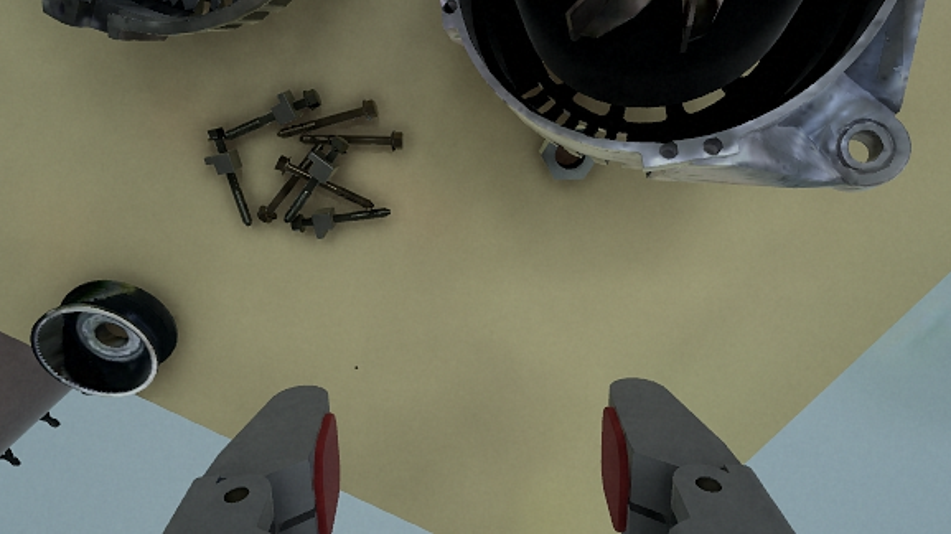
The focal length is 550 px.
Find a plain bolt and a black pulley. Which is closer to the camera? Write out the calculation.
Plain bolt: pixel (394, 139), depth ≈ 25.8 cm
Black pulley: pixel (79, 322), depth ≈ 28.9 cm
Compare the depths: 25.8 < 28.9
Closer: plain bolt
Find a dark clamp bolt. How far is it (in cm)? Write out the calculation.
Location: (325, 168)
Edges: (284, 220), (340, 136)
Size in the image = √((340 - 284)² + (220 - 136)²) = 101 px
Actual size ≈ 5.1 cm
Distance from the camera = focal length × actual size / size in the image = 550 × 5.1 / 101 = 27.8 cm
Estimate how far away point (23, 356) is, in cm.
47.1
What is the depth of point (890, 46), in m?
0.171
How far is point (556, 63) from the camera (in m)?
0.183
